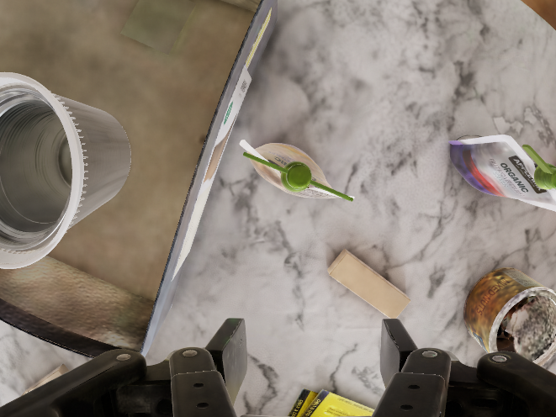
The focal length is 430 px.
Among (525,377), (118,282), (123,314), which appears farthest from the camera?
(118,282)

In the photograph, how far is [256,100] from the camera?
345mm

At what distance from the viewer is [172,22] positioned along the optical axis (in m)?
0.33

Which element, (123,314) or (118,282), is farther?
(118,282)

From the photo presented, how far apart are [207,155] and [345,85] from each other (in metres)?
0.15

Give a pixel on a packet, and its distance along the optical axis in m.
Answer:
(490, 166), 0.297 m

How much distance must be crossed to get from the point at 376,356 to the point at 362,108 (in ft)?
0.76

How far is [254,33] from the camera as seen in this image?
0.24m

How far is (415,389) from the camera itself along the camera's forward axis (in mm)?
77

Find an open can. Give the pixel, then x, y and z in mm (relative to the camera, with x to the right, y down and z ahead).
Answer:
(528,311), at (242, 98, 354)

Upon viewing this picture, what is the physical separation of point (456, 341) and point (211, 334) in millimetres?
240

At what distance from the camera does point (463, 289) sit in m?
0.37

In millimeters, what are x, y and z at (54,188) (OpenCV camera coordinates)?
(-189, -19, 328)

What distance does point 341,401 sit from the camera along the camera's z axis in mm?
387

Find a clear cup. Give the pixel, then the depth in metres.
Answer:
[92, 163], 0.249 metres

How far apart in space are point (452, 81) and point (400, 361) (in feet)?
0.99

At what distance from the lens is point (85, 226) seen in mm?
360

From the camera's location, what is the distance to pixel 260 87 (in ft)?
1.13

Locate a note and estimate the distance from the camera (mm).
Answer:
(161, 17), 328 mm

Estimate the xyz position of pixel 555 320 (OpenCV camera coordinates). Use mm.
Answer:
(255, 101, 324)

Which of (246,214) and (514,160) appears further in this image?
(246,214)
